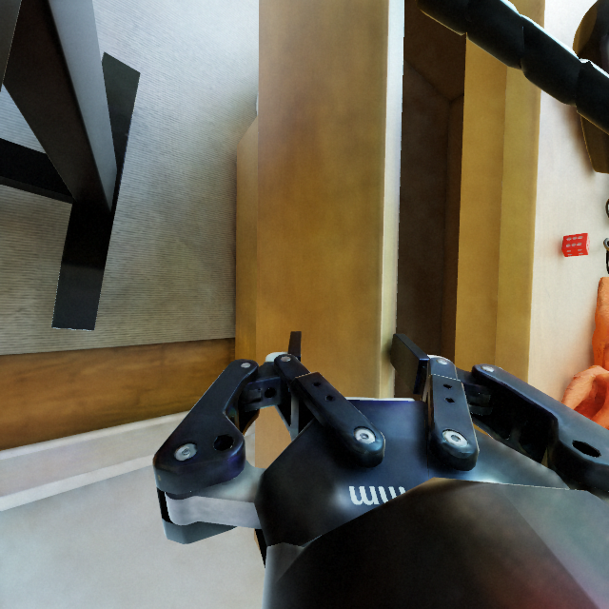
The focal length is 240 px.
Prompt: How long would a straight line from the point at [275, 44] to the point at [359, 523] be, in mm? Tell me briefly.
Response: 405 mm

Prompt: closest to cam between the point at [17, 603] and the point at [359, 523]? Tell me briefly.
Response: Going with the point at [359, 523].

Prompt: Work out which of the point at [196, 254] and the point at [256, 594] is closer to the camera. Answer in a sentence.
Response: The point at [256, 594] is closer to the camera.

